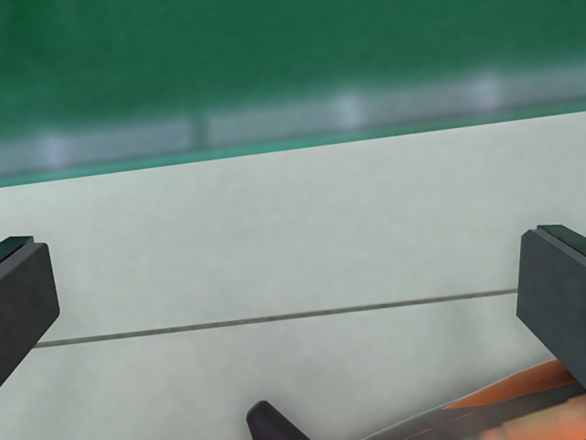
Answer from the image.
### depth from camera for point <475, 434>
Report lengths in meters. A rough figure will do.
0.08

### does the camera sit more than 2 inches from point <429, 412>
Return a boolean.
True

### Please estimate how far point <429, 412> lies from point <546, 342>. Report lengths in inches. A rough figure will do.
1

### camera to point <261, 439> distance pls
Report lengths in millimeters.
82

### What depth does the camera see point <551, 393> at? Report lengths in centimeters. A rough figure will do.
8

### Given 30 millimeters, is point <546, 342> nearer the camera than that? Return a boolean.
False

